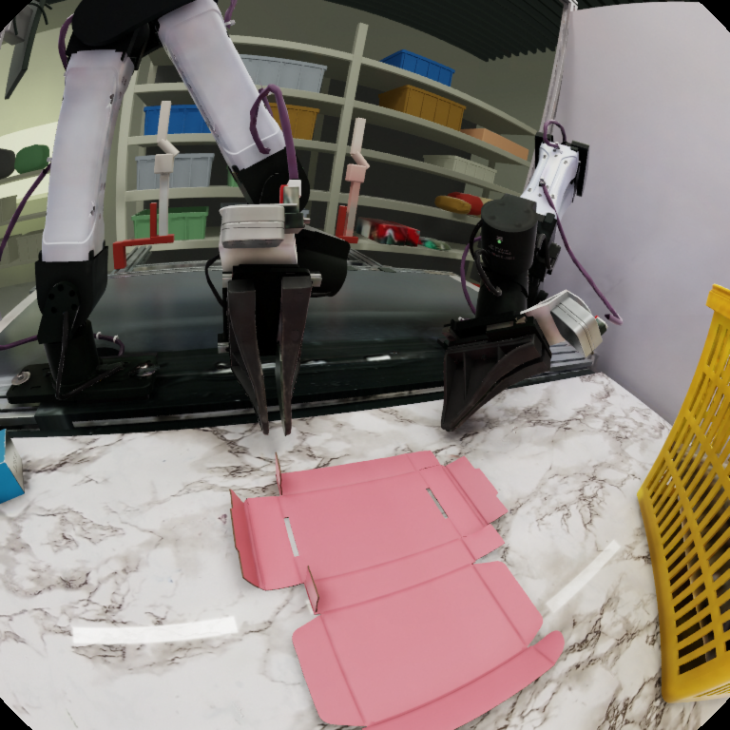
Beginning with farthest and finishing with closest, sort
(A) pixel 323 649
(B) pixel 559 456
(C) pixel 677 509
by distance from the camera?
(B) pixel 559 456
(C) pixel 677 509
(A) pixel 323 649

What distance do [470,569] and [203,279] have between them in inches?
28.10

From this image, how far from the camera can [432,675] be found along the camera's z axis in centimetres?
13.8

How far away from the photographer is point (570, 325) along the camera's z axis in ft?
0.803

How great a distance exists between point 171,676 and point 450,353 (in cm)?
35.8

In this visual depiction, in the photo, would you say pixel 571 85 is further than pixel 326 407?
Yes

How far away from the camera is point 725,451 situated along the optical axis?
15.2 centimetres

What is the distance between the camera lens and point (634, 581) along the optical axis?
7.48 inches

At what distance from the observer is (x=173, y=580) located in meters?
0.167

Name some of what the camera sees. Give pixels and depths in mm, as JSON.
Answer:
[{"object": "unfolded pink box", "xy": [468, 647], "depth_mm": 155}, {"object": "yellow basket", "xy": [657, 521], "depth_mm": 220}]

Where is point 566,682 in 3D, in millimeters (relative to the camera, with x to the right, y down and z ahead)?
(134, 210, 125)

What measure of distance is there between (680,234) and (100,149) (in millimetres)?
856

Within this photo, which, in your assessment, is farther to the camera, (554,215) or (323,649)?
(554,215)

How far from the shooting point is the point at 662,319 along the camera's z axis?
47.4cm

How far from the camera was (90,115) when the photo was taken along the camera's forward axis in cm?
16.4

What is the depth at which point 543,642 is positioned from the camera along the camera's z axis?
0.497 ft

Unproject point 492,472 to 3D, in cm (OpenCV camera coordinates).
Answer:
(12.5, 10.6, 30.7)

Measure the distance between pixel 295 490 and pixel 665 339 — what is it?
0.685m
